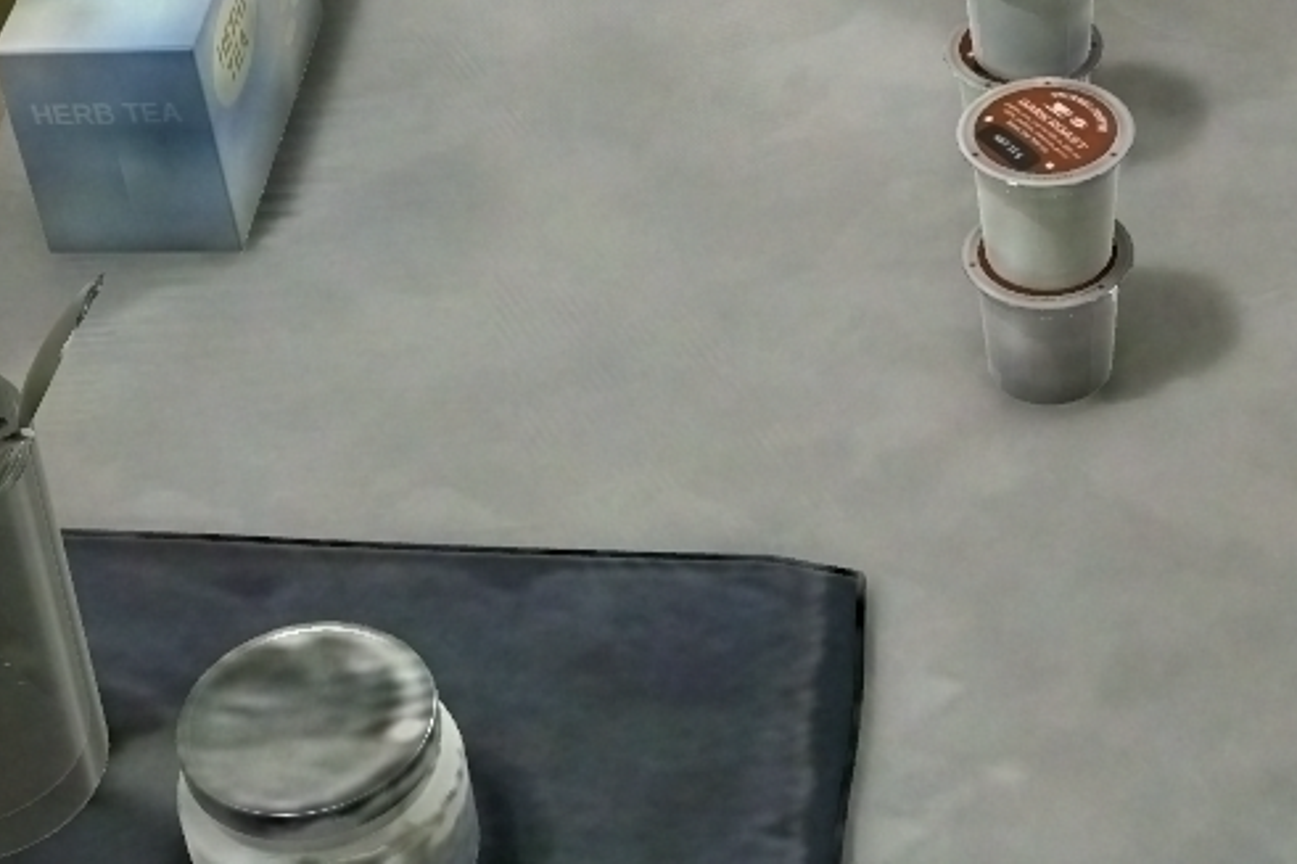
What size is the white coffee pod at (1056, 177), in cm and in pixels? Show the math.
Actual size ≈ 6.0 cm
Edges: (1032, 79), (1082, 282)
Size in the image = √((1082 - 1032)² + (282 - 79)²) = 209 px
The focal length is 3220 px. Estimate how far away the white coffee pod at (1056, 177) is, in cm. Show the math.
Distance = focal length × actual size / size in the image = 3220 × 6.0 / 209 = 92.4 cm
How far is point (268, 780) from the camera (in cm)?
78.9
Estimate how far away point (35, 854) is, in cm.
85.1
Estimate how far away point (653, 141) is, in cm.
107.7
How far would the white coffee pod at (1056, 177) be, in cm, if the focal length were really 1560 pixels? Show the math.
Distance = focal length × actual size / size in the image = 1560 × 6.0 / 209 = 44.8 cm
